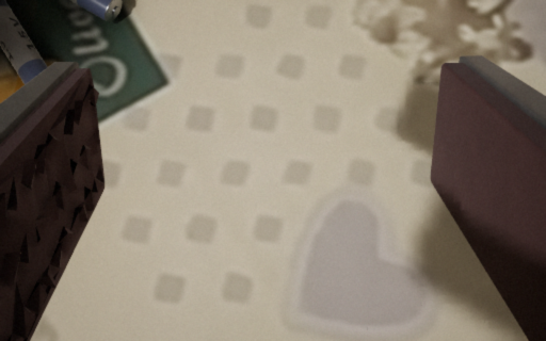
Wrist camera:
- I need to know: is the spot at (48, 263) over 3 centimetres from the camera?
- yes
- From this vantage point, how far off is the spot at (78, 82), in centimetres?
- 8.6 centimetres
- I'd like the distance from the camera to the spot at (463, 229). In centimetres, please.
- 8.5 centimetres
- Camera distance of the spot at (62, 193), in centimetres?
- 7.5 centimetres
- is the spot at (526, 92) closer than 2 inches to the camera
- no
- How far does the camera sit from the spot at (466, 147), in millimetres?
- 83 millimetres
